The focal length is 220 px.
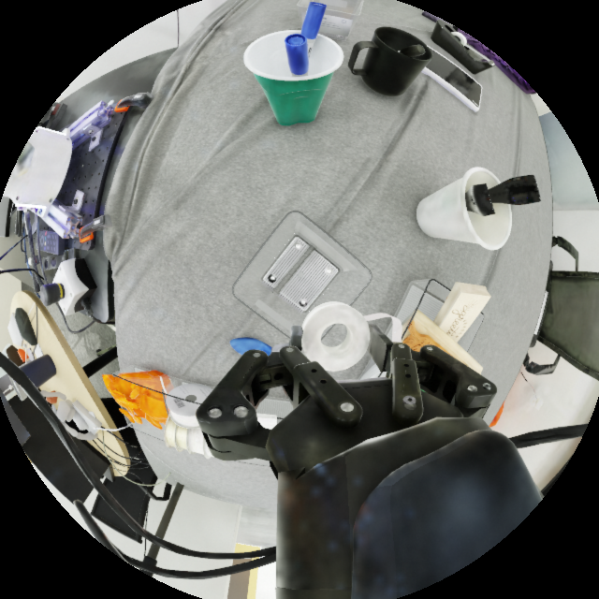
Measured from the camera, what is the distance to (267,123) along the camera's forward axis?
227 mm

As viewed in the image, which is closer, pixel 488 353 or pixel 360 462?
pixel 360 462

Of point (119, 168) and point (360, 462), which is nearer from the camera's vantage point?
point (360, 462)

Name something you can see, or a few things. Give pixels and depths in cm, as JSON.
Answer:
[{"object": "rubber stamp", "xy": [459, 309], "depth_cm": 20.9}]

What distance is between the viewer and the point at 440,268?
0.910 feet

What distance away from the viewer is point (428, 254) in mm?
274

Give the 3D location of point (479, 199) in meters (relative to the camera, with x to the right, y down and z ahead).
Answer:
(0.143, -0.079, 0.117)

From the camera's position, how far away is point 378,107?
222 mm

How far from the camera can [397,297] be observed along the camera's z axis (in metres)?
0.286

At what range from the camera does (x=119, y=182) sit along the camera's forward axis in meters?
0.214

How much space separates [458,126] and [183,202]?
47.5cm

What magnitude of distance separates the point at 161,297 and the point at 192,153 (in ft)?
0.723

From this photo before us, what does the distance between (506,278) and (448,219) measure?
0.852 ft

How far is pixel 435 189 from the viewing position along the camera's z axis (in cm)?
25.1

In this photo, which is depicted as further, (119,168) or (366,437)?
(119,168)

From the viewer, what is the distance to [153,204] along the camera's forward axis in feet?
0.824

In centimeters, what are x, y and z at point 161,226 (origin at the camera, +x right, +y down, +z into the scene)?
(-19.9, -10.5, 25.7)

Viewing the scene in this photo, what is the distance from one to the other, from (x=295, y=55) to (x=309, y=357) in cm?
24.1
